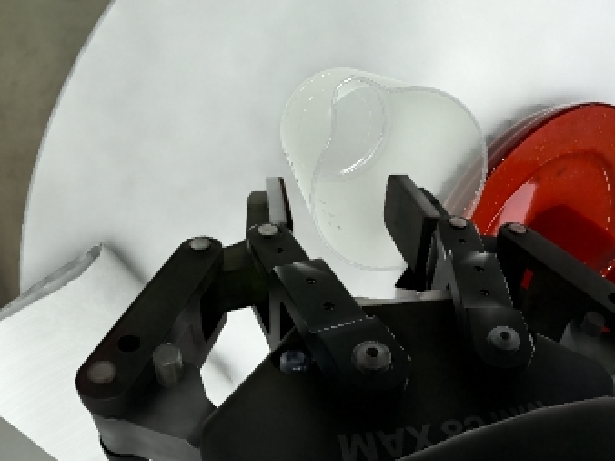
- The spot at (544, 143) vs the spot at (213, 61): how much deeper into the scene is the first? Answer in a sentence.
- It's 2.1 inches deeper.
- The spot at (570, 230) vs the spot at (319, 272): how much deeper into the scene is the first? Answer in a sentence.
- It's 7.6 inches deeper.
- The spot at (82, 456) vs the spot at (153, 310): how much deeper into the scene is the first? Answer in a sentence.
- It's 8.2 inches deeper.
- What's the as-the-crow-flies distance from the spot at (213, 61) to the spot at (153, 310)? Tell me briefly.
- 6.4 inches or so.
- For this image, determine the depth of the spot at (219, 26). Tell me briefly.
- About 8.3 inches from the camera.
